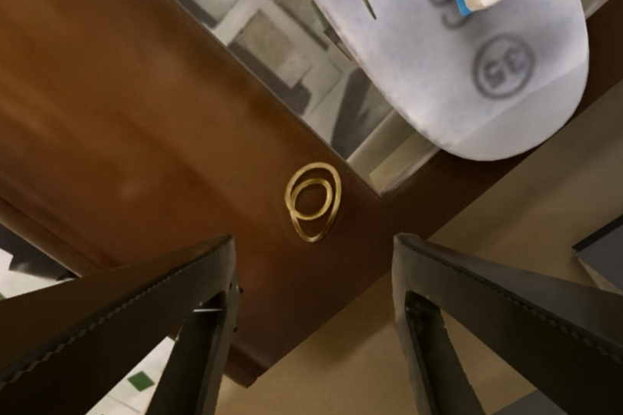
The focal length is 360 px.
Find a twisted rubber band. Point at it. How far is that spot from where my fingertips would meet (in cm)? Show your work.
Where the fingertips would meet: at (314, 259), depth ≈ 8.5 cm
Twisted rubber band: at (289, 204), depth ≈ 11.8 cm
Forward = object depth − fingertip depth = 11.8 − 8.5 = 3.3 cm
Right of the fingertips ≈ -0.7 cm
Down from the fingertips ≈ -1.0 cm
Straight-line distance = √(forward² + right² + down²) = √(3.3² + (-0.7)² + (-1.0)²) = 3.5 cm
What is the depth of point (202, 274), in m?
0.058
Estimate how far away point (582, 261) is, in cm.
20.5
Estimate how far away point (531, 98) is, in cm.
10.0
